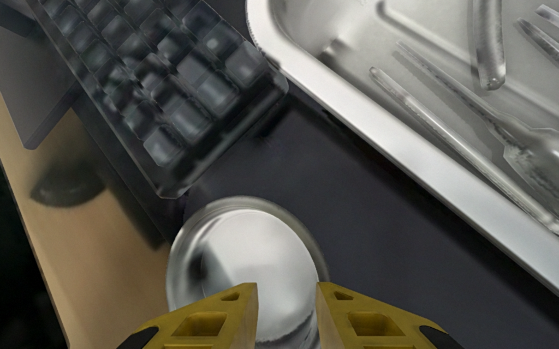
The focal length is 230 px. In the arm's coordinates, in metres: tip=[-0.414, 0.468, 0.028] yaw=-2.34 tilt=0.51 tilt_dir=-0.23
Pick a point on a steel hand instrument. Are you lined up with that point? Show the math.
Steel hand instrument: at (517, 193)
Where the gripper would land: (301, 272)
Gap right in the image ≈ 0.083 m
Gap up in the image ≈ 0.036 m
Image right, in the arm's axes = (cos(yaw), sin(yaw)) = (cos(-2.34), sin(-2.34)) = (-0.696, -0.718)
Image up, in the arm's axes = (-sin(yaw), cos(yaw)) = (0.718, -0.696)
Move = gap right × image right + gap up × image up = 0.083 × (-0.696, -0.718) + 0.036 × (0.718, -0.696) = (-0.032, -0.085) m
New position = tip + move = (-0.414, 0.468) + (-0.032, -0.085) = (-0.446, 0.383) m
Distance to move = √((-0.032)² + (-0.085)²) = 0.091 m
Lined up (within 0.02 m)? 0.091 ≥ 0.02, so no
